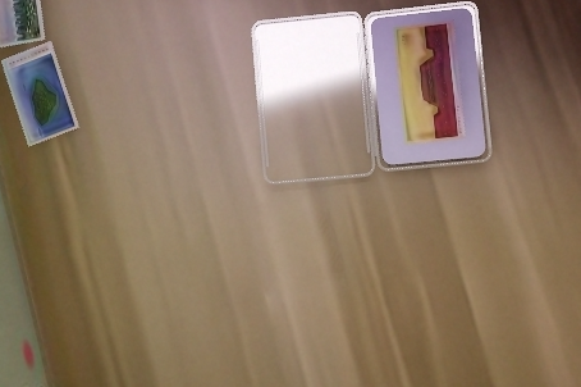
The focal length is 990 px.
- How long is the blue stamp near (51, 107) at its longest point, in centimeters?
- about 5.0 cm
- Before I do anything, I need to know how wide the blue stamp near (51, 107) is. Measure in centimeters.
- about 3.0 cm
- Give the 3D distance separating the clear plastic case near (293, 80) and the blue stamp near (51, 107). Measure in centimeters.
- about 13.2 cm
